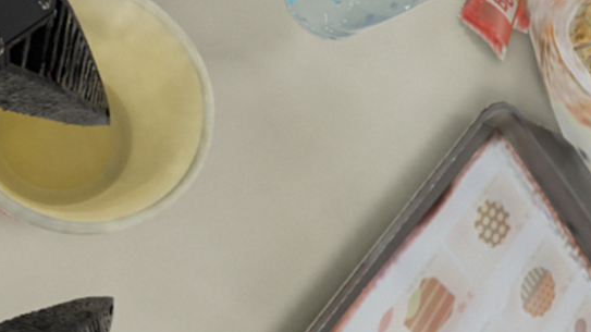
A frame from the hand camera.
Q: Looking at this photo, is point (392, 230) or the red packet @ (491, 8) farther from where the picture was taken?
Options: the red packet @ (491, 8) | point (392, 230)
A: the red packet @ (491, 8)
Q: Estimate the camera's range to point (48, 225).
Options: 209 mm | 341 mm
A: 209 mm
Q: Estimate the true distance between point (576, 143) and the red packet @ (491, 8).
Options: 423 mm | 235 mm | 130 mm
A: 130 mm
Q: Is point (482, 232) further away from the camera than point (124, 142)?
Options: No | Yes
A: Yes
